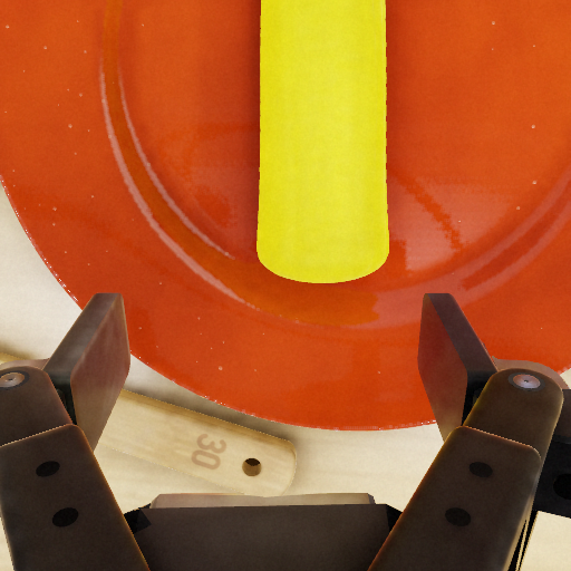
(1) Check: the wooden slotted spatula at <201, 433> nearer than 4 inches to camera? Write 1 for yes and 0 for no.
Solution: 0
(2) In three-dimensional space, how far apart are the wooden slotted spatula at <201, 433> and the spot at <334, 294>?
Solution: ~2.9 inches.
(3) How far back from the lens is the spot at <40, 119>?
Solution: ~8.1 inches.
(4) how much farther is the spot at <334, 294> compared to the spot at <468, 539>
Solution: ~6.4 inches.
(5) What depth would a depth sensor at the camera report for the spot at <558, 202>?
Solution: ~8.5 inches.
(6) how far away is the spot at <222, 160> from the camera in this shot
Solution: ~8.7 inches.
